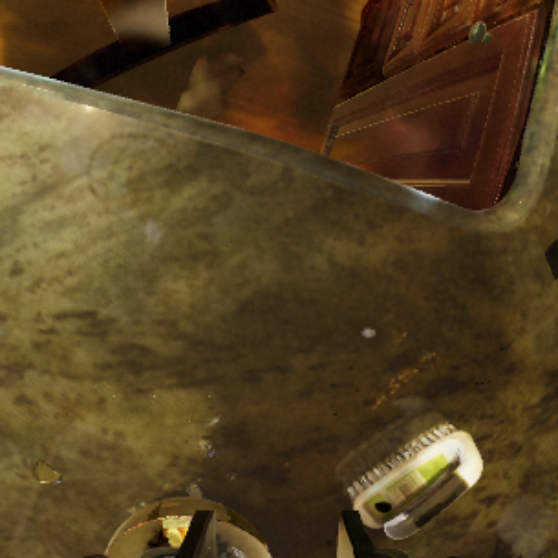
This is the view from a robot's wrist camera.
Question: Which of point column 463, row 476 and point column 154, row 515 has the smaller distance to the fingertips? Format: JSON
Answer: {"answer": "point column 154, row 515"}

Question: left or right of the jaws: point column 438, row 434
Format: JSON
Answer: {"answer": "right"}

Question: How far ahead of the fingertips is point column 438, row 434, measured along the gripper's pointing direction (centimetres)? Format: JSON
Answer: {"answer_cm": 19.0}

